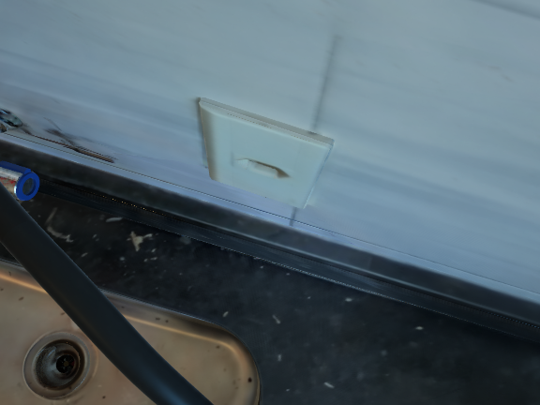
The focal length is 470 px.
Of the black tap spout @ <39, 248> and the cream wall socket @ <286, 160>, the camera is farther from the cream wall socket.
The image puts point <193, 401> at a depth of 276 mm.
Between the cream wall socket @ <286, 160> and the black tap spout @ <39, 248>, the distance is 151 mm.
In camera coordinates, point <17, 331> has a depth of 708 mm.
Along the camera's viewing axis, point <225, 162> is 340 mm out.
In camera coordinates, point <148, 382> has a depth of 261 mm.
